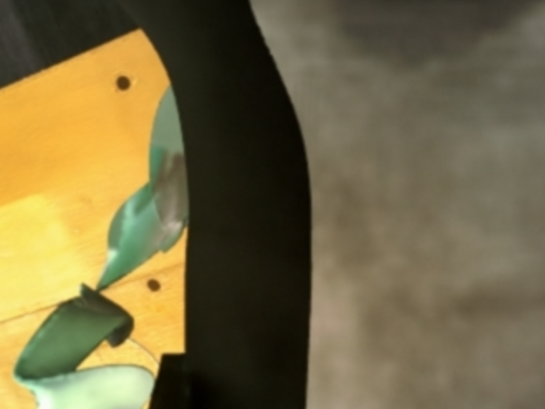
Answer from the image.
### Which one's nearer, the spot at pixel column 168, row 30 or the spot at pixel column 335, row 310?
The spot at pixel column 335, row 310

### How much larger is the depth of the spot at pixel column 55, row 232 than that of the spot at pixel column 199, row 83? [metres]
Around 0.322 m

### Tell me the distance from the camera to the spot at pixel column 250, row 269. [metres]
Around 0.133 m

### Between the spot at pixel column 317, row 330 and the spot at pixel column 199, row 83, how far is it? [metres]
Around 0.056 m

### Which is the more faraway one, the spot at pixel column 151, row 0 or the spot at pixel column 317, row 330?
The spot at pixel column 151, row 0

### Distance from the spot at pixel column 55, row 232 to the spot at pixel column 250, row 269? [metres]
Around 0.365 m

